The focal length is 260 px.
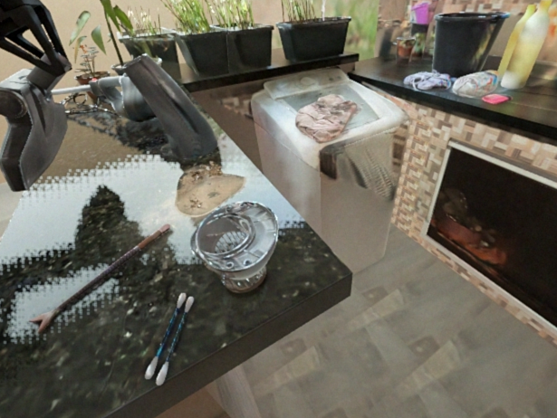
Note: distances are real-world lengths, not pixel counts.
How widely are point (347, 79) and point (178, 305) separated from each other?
125.1cm

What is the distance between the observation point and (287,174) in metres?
1.130

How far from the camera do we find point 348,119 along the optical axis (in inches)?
37.41

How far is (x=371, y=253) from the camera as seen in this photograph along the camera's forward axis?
136.9 cm

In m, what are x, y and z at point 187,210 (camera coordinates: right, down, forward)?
(-0.133, 0.000, 0.408)

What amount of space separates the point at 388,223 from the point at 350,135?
23.13 inches

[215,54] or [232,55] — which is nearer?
[215,54]

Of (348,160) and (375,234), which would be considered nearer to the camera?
(348,160)

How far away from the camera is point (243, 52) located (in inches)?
42.94

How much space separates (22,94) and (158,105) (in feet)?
0.531

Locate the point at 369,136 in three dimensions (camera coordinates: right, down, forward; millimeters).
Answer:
(335, -267, 904)

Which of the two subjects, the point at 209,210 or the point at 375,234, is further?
the point at 375,234

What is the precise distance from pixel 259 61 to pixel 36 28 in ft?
3.058

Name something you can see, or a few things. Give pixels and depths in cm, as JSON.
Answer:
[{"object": "potted plant", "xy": [106, 2], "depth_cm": 76.0}, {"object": "pale yellow bottle", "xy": [530, 32], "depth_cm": 87.0}, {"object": "vacuum filter", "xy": [246, 257], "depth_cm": 24.2}, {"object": "black planter box", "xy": [319, 42], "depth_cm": 116.4}, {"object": "pink cloth", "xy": [309, 120], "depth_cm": 93.0}]

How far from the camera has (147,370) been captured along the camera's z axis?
239mm

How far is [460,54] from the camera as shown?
100.9 centimetres

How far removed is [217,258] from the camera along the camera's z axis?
24.2 centimetres

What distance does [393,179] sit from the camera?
1090 millimetres
